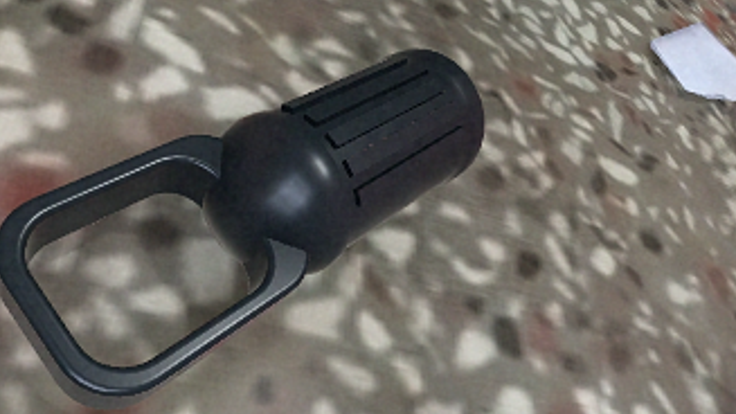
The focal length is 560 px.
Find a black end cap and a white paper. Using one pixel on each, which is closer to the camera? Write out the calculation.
Black end cap: at (345, 158), depth ~ 8.3 cm
White paper: at (701, 70), depth ~ 19.9 cm
Comparison: 8.3 < 19.9
Closer: black end cap
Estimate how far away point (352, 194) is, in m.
0.083
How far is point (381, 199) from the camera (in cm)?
8.9
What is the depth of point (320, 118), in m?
0.083
